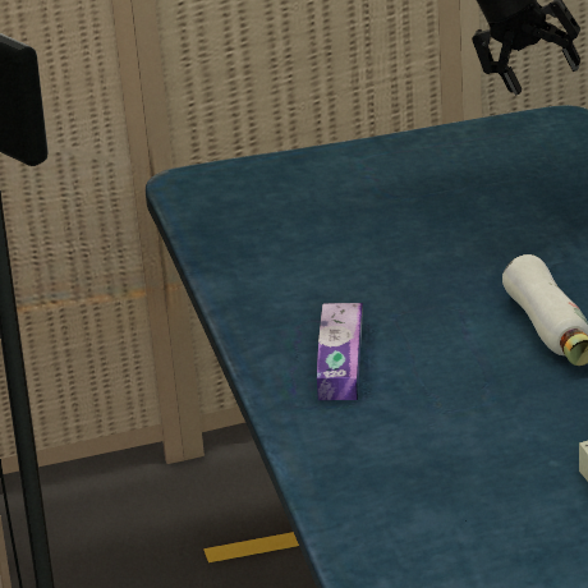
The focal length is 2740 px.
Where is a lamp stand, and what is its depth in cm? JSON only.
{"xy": [22, 390], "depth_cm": 252.7}
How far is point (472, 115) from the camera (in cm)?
462.7
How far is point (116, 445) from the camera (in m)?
4.706
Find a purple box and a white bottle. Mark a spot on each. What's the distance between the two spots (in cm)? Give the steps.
Purple box: at (335, 368), depth: about 356.7 cm
White bottle: at (537, 280), depth: about 369.4 cm
Difference across the image: about 29.0 cm
Depth difference = 369.4 - 356.7 = 12.7 cm
Straight-line distance = sqrt(difference across the image^2 + depth difference^2) = sqrt(29.0^2 + 12.7^2) = 31.7 cm
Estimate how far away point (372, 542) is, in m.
3.308
